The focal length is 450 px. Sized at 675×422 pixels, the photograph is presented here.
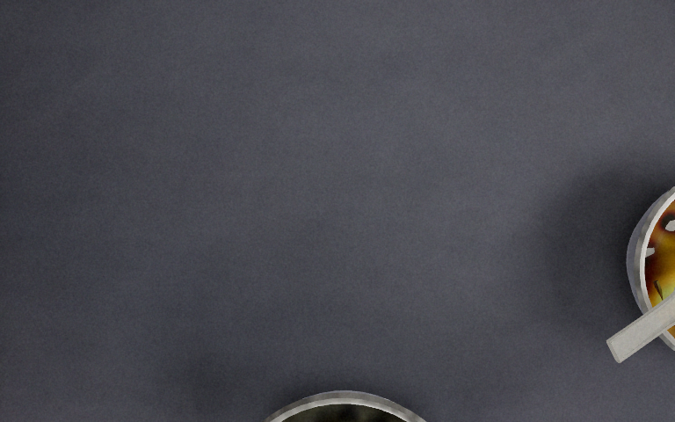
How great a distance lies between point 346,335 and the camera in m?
0.105

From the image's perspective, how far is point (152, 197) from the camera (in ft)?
0.347

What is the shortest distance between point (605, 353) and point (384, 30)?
0.089 metres

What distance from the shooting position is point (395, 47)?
0.103 meters

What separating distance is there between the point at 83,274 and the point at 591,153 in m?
0.121

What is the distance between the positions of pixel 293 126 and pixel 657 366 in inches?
3.92

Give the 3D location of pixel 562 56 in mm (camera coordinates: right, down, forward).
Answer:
(51, -35, 102)

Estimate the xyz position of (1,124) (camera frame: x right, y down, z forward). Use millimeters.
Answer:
(-80, -21, 107)

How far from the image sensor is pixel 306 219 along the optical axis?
0.105 meters

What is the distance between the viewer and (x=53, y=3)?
106 millimetres

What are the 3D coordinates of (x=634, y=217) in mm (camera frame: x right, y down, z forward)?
(67, 1, 102)

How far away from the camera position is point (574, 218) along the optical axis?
10.2 cm

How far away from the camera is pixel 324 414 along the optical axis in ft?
0.256

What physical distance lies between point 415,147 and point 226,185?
1.76 inches

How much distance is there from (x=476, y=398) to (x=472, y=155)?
0.056m

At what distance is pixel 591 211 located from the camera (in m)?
0.102

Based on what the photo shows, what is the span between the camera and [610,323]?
0.102m

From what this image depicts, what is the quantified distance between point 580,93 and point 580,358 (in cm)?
6.0
